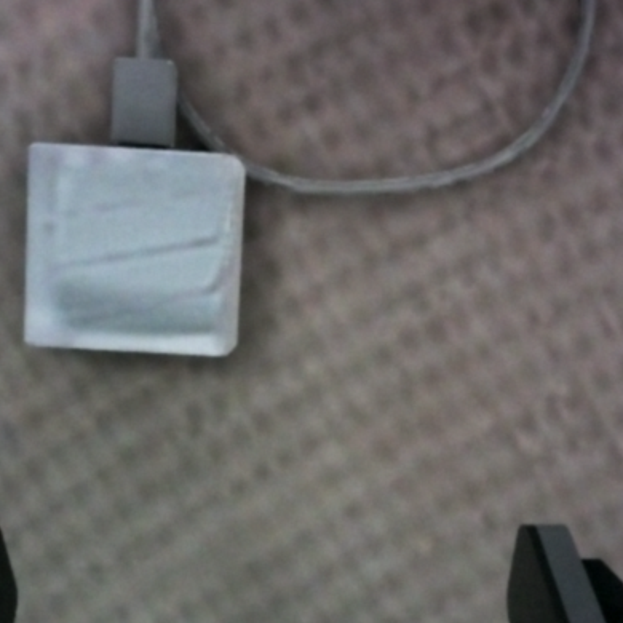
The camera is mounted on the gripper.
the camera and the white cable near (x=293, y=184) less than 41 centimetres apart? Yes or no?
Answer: Yes
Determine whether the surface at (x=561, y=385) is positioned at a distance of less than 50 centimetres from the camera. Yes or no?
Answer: Yes
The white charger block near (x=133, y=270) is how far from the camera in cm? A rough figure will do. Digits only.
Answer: 19
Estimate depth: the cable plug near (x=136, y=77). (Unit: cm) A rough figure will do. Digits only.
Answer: 20
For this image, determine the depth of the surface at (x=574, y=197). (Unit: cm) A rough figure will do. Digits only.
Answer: 22
